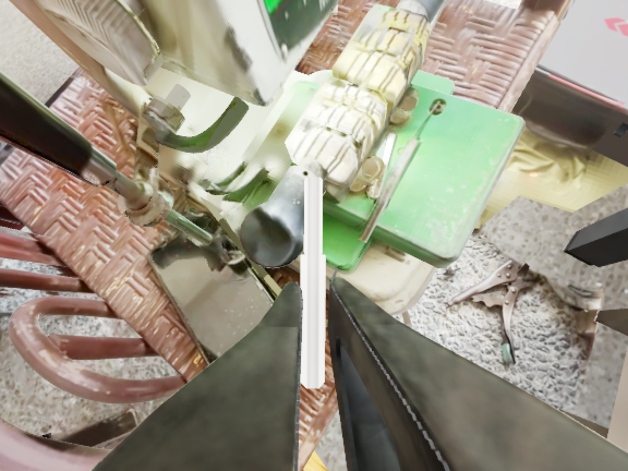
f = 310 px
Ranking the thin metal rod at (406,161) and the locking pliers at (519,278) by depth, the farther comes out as the locking pliers.
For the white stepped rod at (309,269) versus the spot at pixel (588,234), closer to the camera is the white stepped rod at (309,269).
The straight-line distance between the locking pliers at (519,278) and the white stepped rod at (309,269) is 62.7 cm.
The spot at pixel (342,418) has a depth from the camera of 7.4 cm.
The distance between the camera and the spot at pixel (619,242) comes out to 48.8 cm.
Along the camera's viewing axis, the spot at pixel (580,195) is 60.9 cm out.
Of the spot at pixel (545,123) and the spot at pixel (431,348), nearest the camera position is the spot at pixel (431,348).
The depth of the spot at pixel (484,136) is 20.5 cm.
